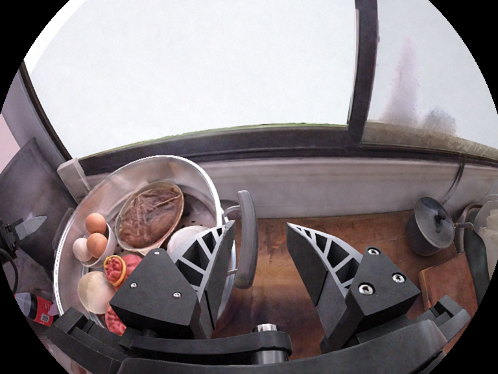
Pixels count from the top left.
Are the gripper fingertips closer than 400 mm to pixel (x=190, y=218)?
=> Yes
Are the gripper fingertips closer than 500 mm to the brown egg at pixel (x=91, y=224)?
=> Yes
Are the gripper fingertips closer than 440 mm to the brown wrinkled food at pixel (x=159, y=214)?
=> Yes
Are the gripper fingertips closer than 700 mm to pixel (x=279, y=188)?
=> Yes
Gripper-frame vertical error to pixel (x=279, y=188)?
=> 54 mm down
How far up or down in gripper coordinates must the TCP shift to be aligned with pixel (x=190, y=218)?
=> 73 mm down
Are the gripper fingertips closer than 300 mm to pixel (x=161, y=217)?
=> Yes
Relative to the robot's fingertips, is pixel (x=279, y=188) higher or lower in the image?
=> Higher
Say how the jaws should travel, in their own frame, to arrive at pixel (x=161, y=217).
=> 162 mm to the left, then 61 mm down, then 153 mm forward
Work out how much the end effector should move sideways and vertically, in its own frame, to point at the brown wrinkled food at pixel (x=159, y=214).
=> 169 mm to the left, then 60 mm down
